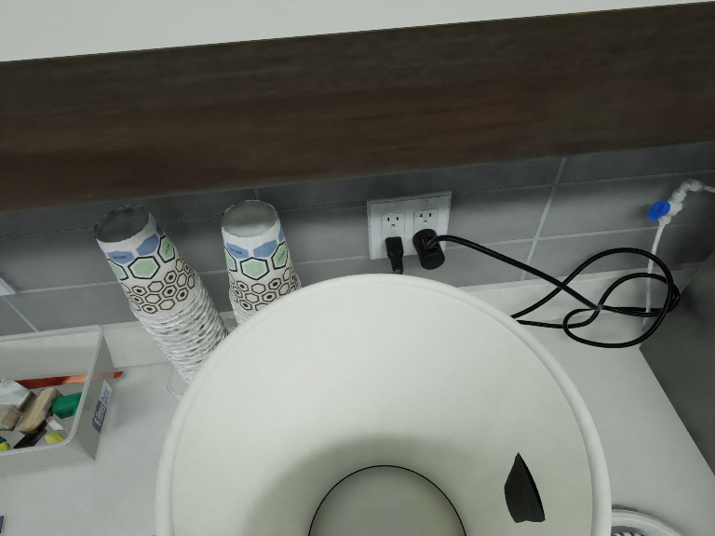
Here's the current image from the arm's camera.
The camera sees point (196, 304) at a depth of 58.0 cm.
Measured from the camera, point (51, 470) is 71.5 cm away.
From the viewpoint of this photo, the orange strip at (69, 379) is 80.5 cm away.
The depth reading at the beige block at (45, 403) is 75.5 cm.
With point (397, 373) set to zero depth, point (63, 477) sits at 55.8 cm.
